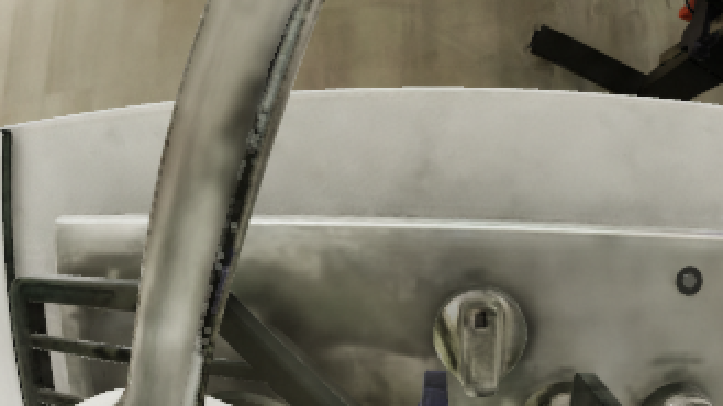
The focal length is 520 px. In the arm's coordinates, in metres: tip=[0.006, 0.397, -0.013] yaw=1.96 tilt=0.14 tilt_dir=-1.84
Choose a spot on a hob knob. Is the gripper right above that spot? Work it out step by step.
Hob knob: at (466, 343)
Going straight down, the gripper lands at: (500, 346)
Offset right in the picture ~ -0.015 m
Offset up in the picture ~ 0.005 m
Picture right, in the arm's axes = (cos(yaw), sin(yaw)) = (cos(1.96), sin(1.96)) = (-0.379, 0.925)
Picture up, in the arm's axes = (-sin(yaw), cos(yaw)) = (-0.925, -0.379)
Move = offset right * picture right + offset up * picture up = -0.015 * (-0.379, 0.925) + 0.005 * (-0.925, -0.379) = (0.001, -0.016) m
New position = tip + move = (0.006, 0.397) + (0.001, -0.016) = (0.007, 0.381) m
Length of the move = sqrt(0.001**2 + (-0.016)**2) = 0.016 m
Lined up (within 0.02 m)? 0.016 < 0.02, so yes
